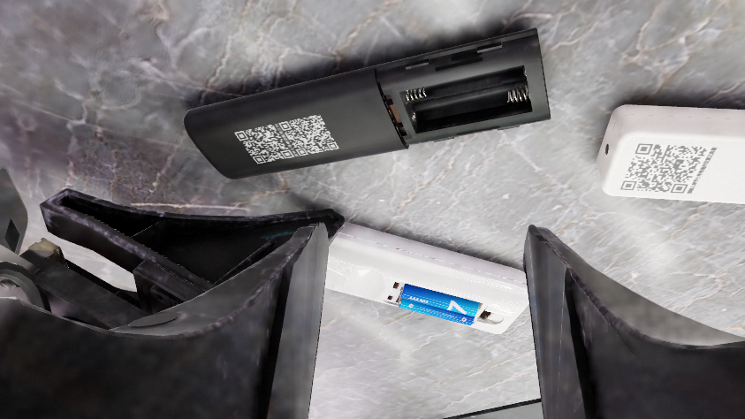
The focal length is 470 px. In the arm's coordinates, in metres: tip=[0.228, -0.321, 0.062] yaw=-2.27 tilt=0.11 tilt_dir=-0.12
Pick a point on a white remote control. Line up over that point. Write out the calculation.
White remote control: at (742, 156)
Where the gripper would land: (438, 97)
Error right in the picture ≈ 0.115 m
Error up in the picture ≈ -0.013 m
Picture right, in the arm's axes = (cos(yaw), sin(yaw)) = (cos(-2.27), sin(-2.27)) = (-0.644, -0.765)
Picture up, in the arm's axes = (-sin(yaw), cos(yaw)) = (0.765, -0.644)
Move = error right × picture right + error up × picture up = 0.115 × (-0.644, -0.765) + (-0.013) × (0.765, -0.644) = (-0.084, -0.080) m
Target = tip + move = (0.228, -0.321) + (-0.084, -0.080) = (0.144, -0.401) m
Length of the move = √((-0.084)² + (-0.080)²) = 0.116 m
Lined up before the move (within 0.02 m)? 0.116 ≥ 0.02, so no
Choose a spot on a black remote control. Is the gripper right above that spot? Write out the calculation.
Black remote control: at (291, 139)
Where the gripper would land: (438, 97)
Error right in the picture ≈ -0.062 m
Error up in the picture ≈ -0.017 m
Picture right, in the arm's axes = (cos(yaw), sin(yaw)) = (cos(-2.27), sin(-2.27)) = (-0.644, -0.765)
Picture up, in the arm's axes = (-sin(yaw), cos(yaw)) = (0.765, -0.644)
Move = error right × picture right + error up × picture up = -0.062 × (-0.644, -0.765) + (-0.017) × (0.765, -0.644) = (0.027, 0.058) m
Target = tip + move = (0.228, -0.321) + (0.027, 0.058) = (0.255, -0.263) m
Length of the move = √(0.027² + 0.058²) = 0.064 m
Lined up (within 0.02 m)? 0.064 ≥ 0.02, so no
